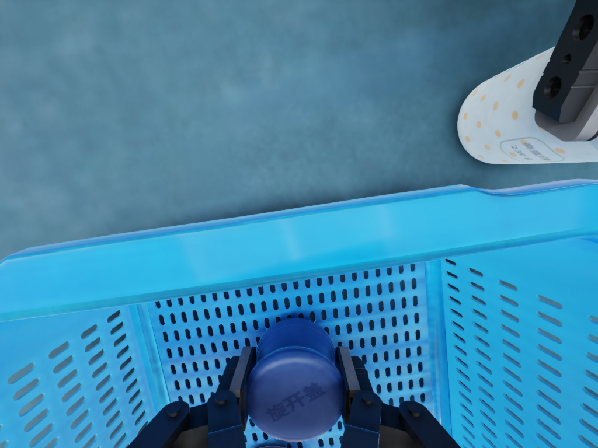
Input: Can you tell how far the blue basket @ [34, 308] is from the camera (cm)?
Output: 8.5
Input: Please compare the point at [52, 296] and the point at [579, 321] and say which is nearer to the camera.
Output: point at [52, 296]
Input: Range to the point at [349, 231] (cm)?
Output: 8.2
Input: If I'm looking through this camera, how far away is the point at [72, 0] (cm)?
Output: 16.5
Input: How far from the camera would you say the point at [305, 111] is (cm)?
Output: 17.7
